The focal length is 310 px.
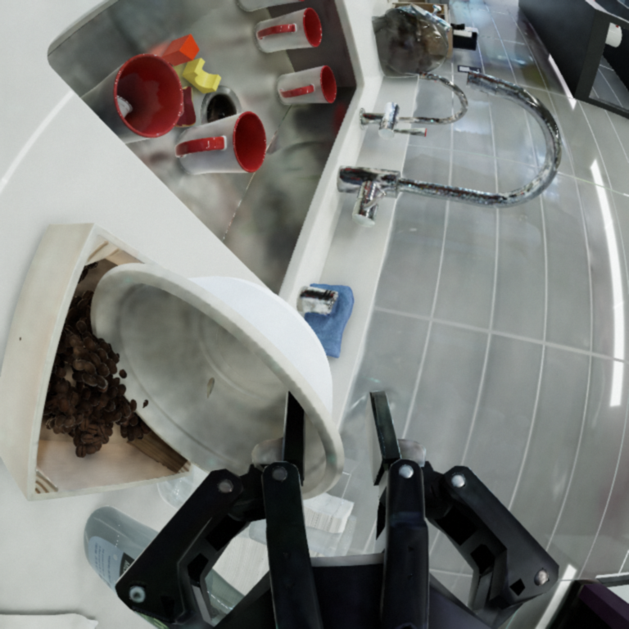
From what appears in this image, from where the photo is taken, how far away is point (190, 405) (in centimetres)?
20.2

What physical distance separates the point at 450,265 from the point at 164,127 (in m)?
0.479

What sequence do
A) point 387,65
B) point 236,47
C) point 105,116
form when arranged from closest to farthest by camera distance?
point 105,116 < point 236,47 < point 387,65

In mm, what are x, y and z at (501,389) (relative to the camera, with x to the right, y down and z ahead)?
(295, 118, 421)

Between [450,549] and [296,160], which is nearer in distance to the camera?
[450,549]

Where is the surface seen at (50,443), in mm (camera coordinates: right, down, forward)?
(-166, 81, 134)

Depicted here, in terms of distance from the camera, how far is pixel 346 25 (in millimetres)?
441

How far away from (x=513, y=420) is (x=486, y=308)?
0.623ft

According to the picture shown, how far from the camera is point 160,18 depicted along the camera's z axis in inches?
10.02

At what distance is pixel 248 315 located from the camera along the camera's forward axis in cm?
11.3

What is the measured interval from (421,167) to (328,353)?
44.2 centimetres

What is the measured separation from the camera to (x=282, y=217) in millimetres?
511

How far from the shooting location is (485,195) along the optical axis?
0.455m

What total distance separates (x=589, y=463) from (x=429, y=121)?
71.9 centimetres

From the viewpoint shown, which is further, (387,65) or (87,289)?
(387,65)

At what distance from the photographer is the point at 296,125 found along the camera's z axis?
0.590 m

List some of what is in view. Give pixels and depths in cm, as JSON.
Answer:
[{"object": "faucet", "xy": [549, 161], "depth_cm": 33.6}, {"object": "red white mug", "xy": [287, 33], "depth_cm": 41.4}, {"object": "red toy block", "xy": [172, 55], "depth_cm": 28.9}, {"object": "coffee beans", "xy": [104, 354], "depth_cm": 14.1}]

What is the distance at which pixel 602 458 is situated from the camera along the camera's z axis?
324mm
